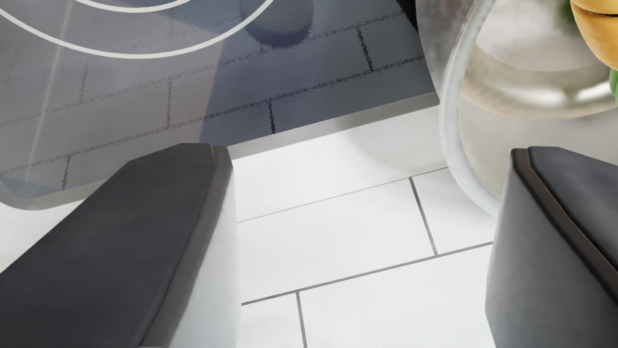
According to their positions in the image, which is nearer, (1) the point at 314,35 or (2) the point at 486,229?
(1) the point at 314,35

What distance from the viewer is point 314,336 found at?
0.650 ft

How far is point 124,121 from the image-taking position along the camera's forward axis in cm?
18.7

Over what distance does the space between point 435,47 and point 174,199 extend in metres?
0.095

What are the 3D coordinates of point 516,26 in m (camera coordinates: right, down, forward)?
(0.061, -0.043, 0.180)

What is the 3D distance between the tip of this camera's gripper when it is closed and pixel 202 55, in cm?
10.8

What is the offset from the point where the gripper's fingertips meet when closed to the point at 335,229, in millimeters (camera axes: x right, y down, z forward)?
(3, 15, 144)

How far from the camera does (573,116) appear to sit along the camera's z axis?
0.649 ft

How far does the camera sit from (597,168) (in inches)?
2.69

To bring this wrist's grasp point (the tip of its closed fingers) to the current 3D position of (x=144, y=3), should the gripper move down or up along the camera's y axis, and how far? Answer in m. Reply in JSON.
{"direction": "up", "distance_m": 0.049}

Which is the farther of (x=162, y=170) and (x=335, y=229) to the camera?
(x=335, y=229)

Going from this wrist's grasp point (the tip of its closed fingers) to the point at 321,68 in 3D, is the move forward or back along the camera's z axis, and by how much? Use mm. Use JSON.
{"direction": "forward", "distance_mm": 103}

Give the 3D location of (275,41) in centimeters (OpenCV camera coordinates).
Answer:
(-0.9, -3.7, 17.4)

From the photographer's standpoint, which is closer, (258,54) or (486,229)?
(258,54)

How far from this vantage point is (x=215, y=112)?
18.9 centimetres

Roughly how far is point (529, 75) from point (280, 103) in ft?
0.259

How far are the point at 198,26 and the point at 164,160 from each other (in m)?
0.105

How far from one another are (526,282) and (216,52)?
0.128 m

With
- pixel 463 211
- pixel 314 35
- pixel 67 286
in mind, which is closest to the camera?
pixel 67 286

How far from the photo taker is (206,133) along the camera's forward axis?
19.5 centimetres

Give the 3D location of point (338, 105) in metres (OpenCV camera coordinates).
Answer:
(0.009, -0.022, 0.194)

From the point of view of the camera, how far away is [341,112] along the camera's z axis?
197 millimetres

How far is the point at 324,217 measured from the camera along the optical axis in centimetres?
22.8

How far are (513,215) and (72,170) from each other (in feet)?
0.536

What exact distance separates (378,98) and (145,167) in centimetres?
13.5

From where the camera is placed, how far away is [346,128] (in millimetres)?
203

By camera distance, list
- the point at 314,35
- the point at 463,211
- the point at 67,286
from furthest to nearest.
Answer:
the point at 463,211 > the point at 314,35 > the point at 67,286
